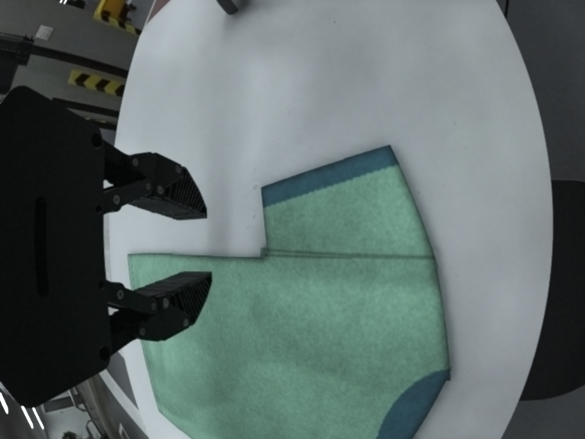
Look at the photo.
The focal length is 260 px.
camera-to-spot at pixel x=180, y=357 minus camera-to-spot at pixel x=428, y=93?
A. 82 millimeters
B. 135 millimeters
B. 135 millimeters
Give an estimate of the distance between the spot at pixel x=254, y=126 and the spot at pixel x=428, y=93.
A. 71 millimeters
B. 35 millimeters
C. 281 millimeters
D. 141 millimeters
D. 141 millimeters
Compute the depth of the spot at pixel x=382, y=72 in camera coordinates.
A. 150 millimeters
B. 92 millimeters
A. 150 millimeters
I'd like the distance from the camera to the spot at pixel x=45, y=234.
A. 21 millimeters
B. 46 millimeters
B. 46 millimeters
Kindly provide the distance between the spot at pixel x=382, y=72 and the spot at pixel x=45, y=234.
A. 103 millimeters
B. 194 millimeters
B. 194 millimeters
